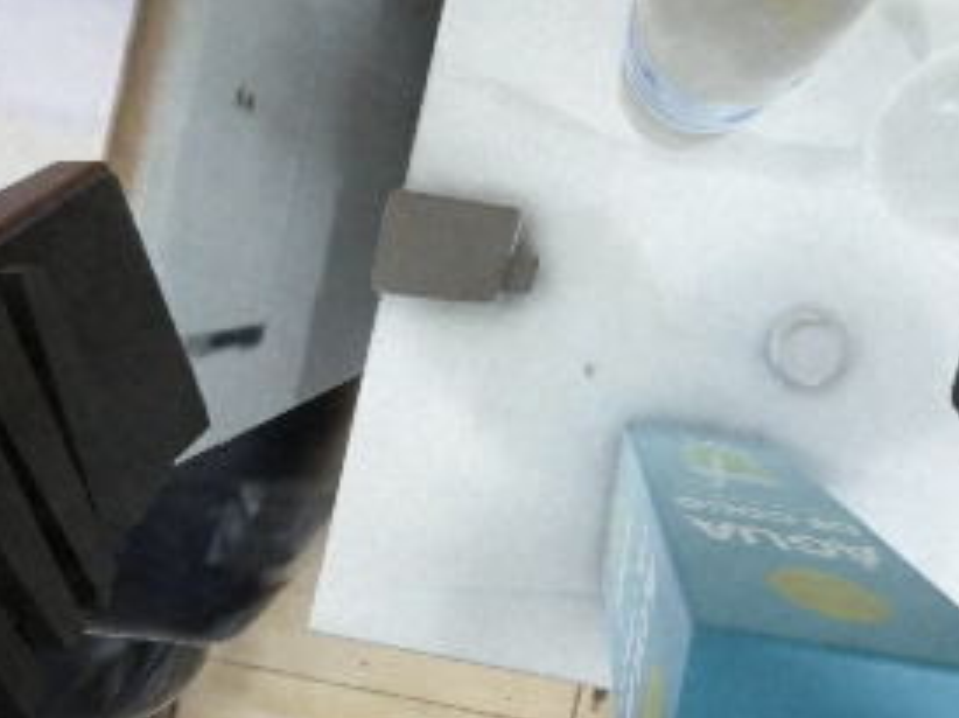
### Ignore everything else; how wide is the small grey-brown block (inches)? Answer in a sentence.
My estimate is 1.8 inches.

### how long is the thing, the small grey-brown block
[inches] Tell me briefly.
2.9 inches end to end.

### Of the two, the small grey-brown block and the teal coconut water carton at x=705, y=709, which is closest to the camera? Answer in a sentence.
The teal coconut water carton is closer to the camera.

